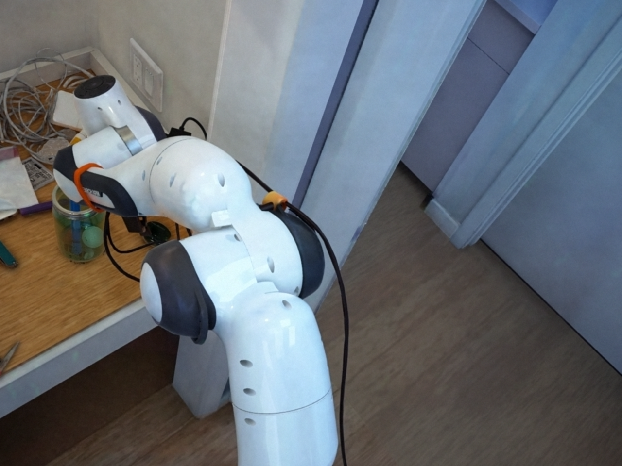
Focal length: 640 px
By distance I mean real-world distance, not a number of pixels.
how far away is the spot at pixel (74, 381) from the spot at pixel (94, 0)
1.07 meters
Estimate the distance between the camera and the spot at pixel (545, 37).
1.83 meters
Along the camera's viewing axis, how much farther is the spot at pixel (510, 294) than the spot at pixel (139, 145)?
1.43 meters
How far is the spot at pixel (545, 37) from the spot at pixel (139, 145)?
1.33 meters
Of the two, the spot at pixel (94, 0) and the spot at pixel (345, 114), which is closest to the camera?
the spot at pixel (345, 114)
At what distance from the camera does the spot at pixel (503, 351) appear?
2.27 meters
How far is the spot at pixel (74, 381) from where the picture was taken?
1.86 meters
